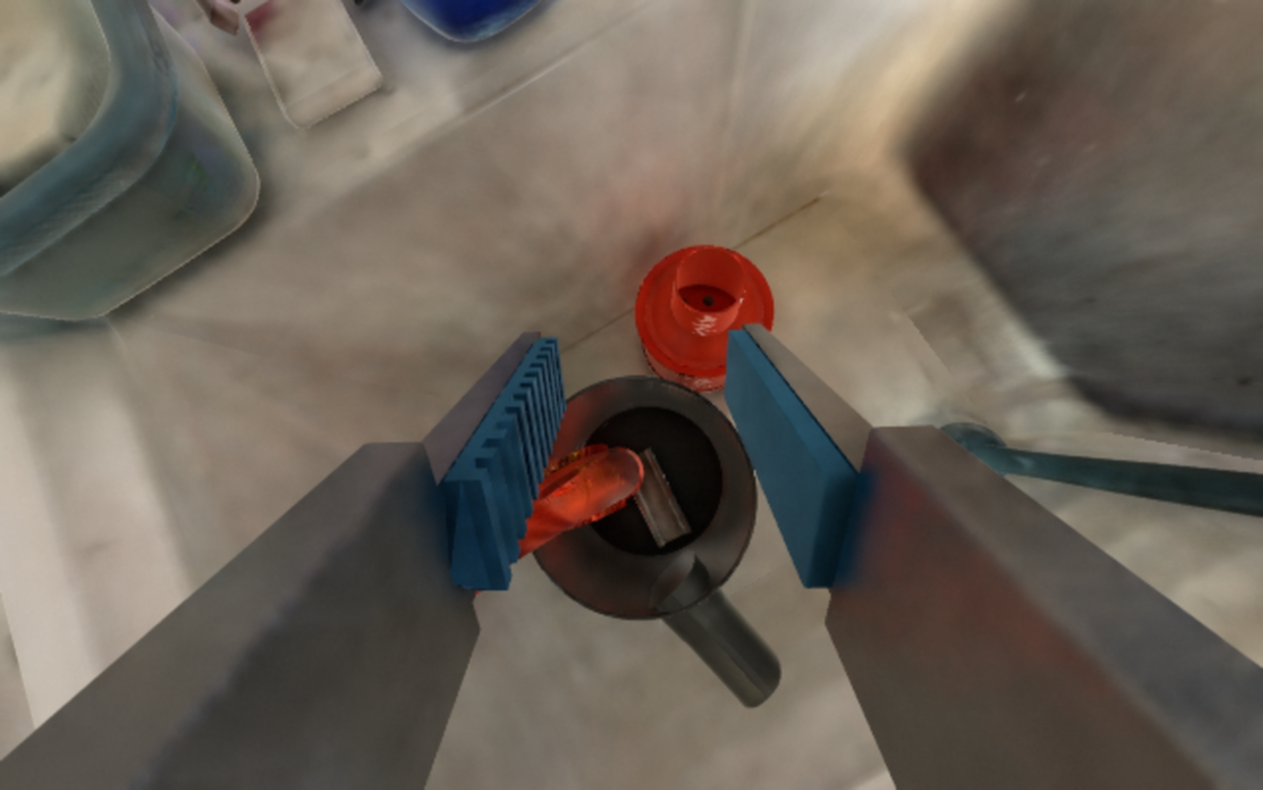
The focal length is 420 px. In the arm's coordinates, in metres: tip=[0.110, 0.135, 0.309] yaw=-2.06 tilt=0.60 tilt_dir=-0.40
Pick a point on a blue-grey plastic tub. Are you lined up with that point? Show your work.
Blue-grey plastic tub: at (97, 255)
Where the gripper would land if lowered straight down: (664, 434)
Error right in the image ≈ -0.199 m
Error up in the image ≈ 0.058 m
Image right, in the arm's axes = (cos(yaw), sin(yaw)) = (cos(-2.06), sin(-2.06)) = (-0.470, -0.883)
Image up, in the arm's axes = (-sin(yaw), cos(yaw)) = (0.883, -0.470)
Move = error right · image right + error up · image up = -0.199 · (-0.470, -0.883) + 0.058 · (0.883, -0.470) = (0.145, 0.148) m
Goal = tip + move = (0.110, 0.135) + (0.145, 0.148) = (0.255, 0.283) m
Distance to move = √(0.145² + 0.148²) = 0.207 m
Lined up (within 0.02 m)? 0.207 ≥ 0.02, so no
